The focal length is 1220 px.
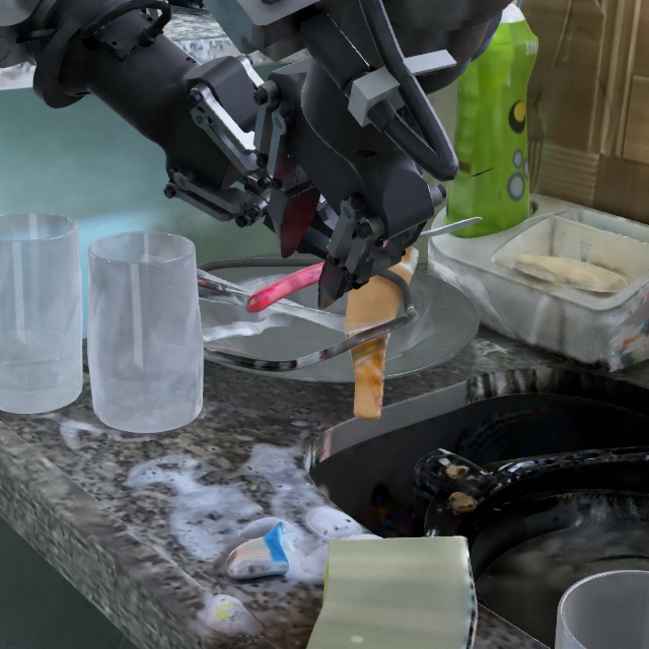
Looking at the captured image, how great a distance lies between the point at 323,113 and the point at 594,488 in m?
0.445

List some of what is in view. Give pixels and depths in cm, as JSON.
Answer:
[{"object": "red handled spoon", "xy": [256, 300], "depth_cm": 59.4}, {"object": "frosted glass", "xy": [160, 277], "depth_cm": 72.7}, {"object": "cream soap bar", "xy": [585, 273], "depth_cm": 91.1}]

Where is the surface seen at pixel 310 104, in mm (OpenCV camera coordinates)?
(-5, -86, 482)

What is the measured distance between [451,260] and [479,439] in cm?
15.9

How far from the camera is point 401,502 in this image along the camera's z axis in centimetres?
85.1

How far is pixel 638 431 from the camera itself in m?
0.870

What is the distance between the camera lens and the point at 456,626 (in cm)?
54.2

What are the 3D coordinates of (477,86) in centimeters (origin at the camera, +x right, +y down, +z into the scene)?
(11.8, -18.4, 94.7)

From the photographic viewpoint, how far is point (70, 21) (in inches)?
24.64

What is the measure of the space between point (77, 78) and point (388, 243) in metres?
0.211

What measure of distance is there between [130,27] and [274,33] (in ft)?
0.908

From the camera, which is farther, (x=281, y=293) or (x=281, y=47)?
(x=281, y=293)

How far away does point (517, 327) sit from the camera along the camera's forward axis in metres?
0.931

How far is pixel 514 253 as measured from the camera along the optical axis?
0.973 m

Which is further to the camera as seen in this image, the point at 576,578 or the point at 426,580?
the point at 576,578

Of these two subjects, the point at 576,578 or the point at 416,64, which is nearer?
the point at 416,64

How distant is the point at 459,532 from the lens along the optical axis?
766mm

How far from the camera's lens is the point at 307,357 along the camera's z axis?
30.79 inches
